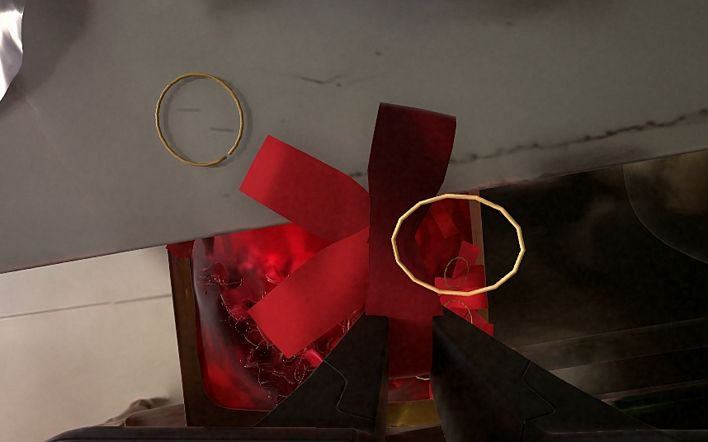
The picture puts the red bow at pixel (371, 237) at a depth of 3.9 inches.
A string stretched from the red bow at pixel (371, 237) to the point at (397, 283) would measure 0.5 inches.
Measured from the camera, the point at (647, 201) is 23.5 inches away.
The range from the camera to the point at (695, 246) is 22.3 inches.
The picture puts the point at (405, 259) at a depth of 3.9 inches.
